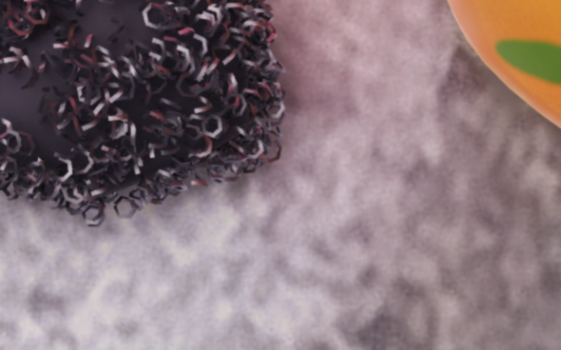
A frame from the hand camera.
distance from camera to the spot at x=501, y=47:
16 cm
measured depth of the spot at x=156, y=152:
16 cm
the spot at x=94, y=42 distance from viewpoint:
15 cm
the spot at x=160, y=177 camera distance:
16 cm
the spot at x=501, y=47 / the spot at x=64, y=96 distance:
7 cm
